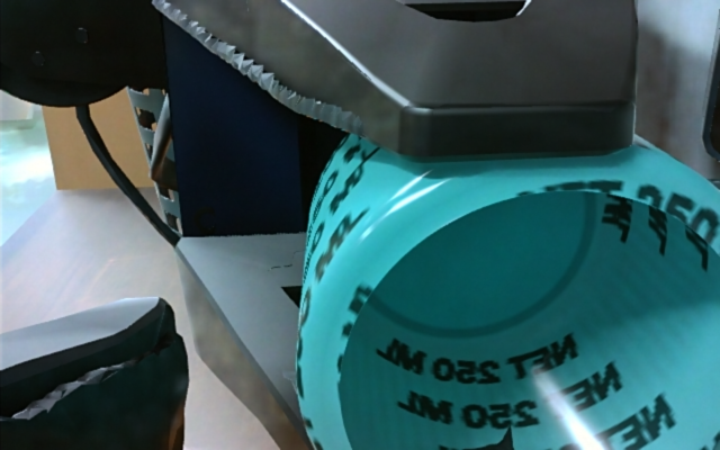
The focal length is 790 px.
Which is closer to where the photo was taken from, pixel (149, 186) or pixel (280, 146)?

Pixel (280, 146)

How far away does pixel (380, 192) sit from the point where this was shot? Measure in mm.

50 millimetres

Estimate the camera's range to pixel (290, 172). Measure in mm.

124 millimetres

